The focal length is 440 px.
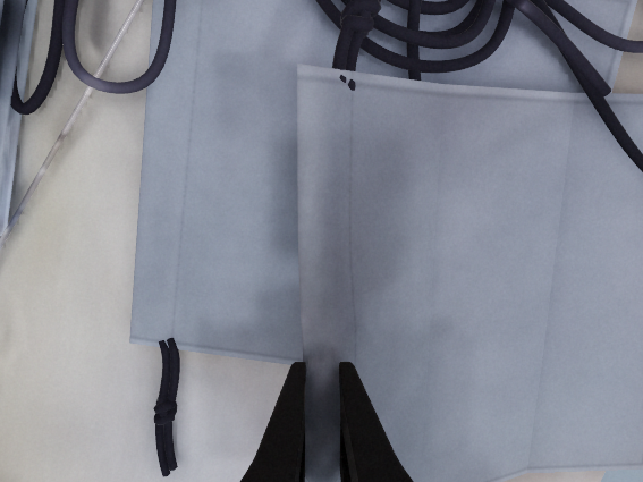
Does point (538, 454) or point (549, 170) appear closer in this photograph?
point (549, 170)

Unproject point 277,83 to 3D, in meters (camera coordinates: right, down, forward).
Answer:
(-0.016, -0.058, 0.161)

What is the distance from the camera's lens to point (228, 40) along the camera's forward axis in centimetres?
15.8

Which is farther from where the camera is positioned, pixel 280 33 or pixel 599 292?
pixel 599 292

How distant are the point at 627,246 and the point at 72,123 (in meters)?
0.218

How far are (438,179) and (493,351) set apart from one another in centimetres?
7.3

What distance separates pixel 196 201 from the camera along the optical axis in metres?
0.170

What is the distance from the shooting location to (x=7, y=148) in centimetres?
16.4

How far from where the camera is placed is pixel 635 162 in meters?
0.168

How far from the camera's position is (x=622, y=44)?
158mm

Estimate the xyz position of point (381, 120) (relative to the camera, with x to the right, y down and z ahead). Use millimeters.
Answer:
(17, -34, 126)

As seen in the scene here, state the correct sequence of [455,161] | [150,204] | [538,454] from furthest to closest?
[538,454]
[150,204]
[455,161]

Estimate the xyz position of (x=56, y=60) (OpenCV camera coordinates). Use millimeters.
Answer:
(-95, -65, 156)

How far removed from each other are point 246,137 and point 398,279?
77 millimetres

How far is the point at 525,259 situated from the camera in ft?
0.552

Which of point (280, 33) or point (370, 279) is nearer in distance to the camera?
point (370, 279)

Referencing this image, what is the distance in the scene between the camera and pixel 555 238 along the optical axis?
0.172 meters

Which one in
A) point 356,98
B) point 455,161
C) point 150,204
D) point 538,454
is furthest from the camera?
point 538,454

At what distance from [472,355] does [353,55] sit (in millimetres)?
116

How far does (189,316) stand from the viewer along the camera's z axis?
180 millimetres

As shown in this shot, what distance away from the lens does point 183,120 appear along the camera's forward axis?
0.163 meters

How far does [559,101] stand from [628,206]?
51 millimetres

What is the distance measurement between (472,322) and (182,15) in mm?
152
